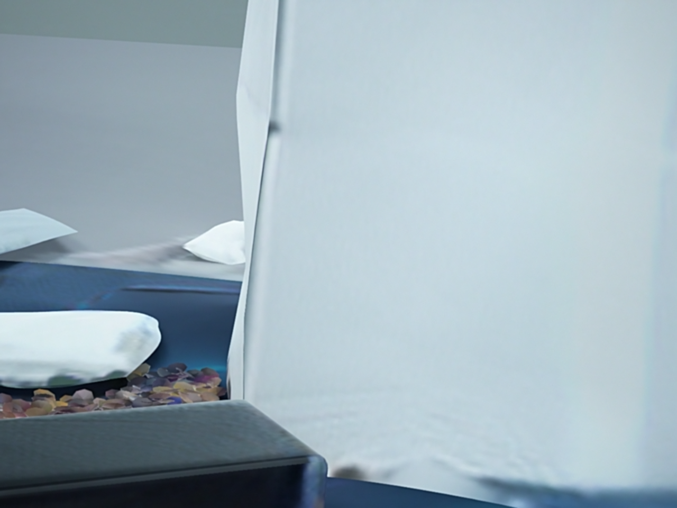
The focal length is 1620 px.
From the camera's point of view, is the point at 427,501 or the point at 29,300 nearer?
the point at 427,501

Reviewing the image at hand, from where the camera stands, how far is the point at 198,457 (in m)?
0.45

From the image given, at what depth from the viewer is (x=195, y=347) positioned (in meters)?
0.74

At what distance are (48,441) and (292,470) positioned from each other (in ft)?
0.22

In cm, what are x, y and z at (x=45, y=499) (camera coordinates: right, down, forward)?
(-7.6, 6.3, 41.7)

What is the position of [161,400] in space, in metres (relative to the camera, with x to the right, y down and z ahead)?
(-0.068, 0.056, 0.622)

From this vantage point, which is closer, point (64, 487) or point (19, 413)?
point (64, 487)

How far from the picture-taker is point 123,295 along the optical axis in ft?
2.68

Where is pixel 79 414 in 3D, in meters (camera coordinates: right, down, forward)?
(-0.076, 0.047, 0.474)

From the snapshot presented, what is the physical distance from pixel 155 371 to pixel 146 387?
0.156 feet

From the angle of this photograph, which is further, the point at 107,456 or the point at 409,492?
the point at 409,492

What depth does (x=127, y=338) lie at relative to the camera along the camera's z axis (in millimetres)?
696

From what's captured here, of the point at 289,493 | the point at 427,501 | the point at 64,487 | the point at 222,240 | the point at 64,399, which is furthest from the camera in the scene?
the point at 222,240

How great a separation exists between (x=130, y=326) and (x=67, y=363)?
0.203 feet

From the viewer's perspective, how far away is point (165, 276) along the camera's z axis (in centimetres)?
86.1

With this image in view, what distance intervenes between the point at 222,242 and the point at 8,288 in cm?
16.4

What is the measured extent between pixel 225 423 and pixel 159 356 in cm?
24.5

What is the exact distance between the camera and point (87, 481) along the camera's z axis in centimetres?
42.4

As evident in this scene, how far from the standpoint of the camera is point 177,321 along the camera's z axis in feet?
2.55

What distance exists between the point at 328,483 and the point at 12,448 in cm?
17.0

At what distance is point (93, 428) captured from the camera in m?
0.46

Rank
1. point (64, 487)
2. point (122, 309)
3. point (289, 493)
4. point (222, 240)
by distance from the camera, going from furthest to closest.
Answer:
point (222, 240) → point (122, 309) → point (289, 493) → point (64, 487)

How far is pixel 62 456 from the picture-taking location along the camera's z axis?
440 millimetres
